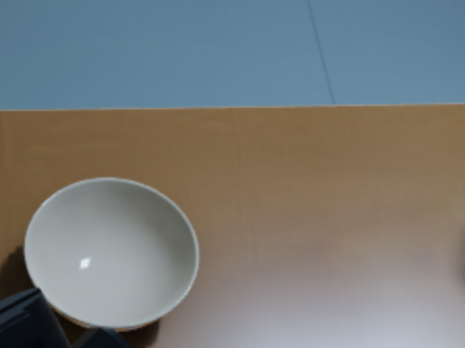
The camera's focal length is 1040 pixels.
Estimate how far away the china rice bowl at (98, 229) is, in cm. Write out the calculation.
True size ≈ 14.1 cm
Edge pixels: (53, 194), (169, 311)
Apparent size = √((169 - 53)² + (311 - 194)²) = 165 px
Distance from the camera = focal length · true size / apparent size = 1040 · 14.1 / 165 = 88.9 cm
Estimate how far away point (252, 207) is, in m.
0.984
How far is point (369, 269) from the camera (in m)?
0.976
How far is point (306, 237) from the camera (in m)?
0.980
